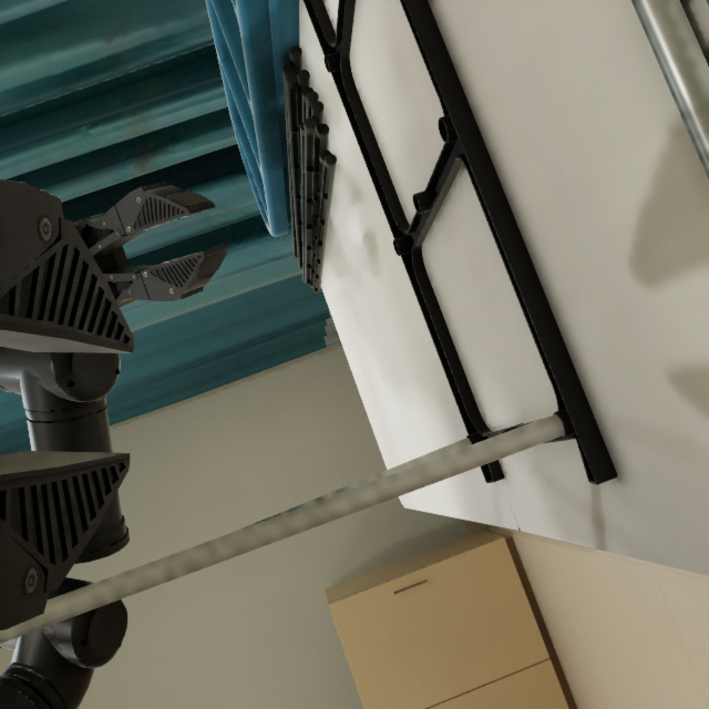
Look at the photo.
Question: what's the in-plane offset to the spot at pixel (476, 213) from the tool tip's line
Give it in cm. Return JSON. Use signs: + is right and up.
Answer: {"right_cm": 11.3, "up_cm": 8.7}

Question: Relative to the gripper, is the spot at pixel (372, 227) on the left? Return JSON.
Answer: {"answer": false}

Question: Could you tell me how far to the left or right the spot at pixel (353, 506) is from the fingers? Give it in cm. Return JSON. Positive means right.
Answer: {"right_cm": 6.2}

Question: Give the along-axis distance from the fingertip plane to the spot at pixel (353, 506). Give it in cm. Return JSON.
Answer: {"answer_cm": 10.3}

